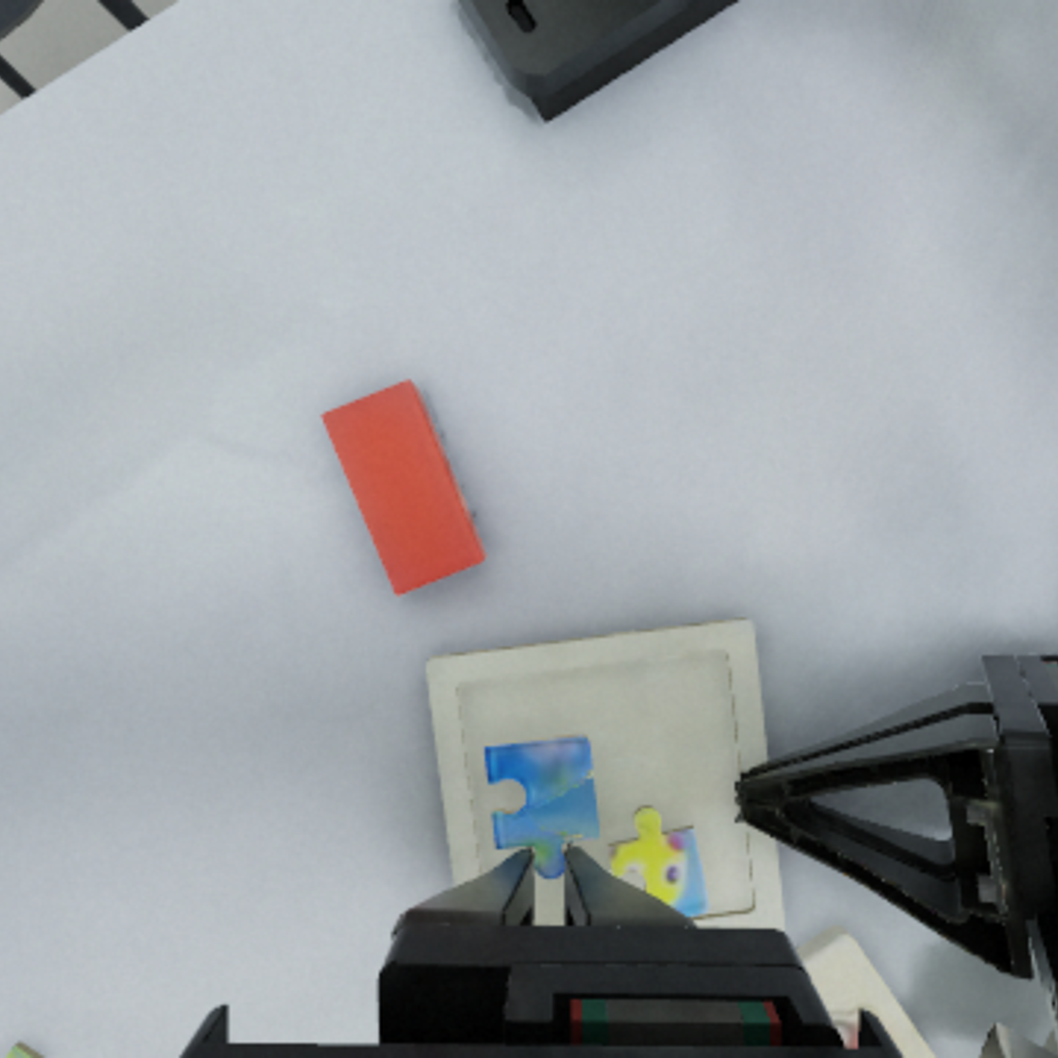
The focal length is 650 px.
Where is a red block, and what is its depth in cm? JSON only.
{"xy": [407, 512], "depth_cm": 19.8}
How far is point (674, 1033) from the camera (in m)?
0.091
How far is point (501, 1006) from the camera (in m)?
0.102
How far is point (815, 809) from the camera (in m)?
0.205
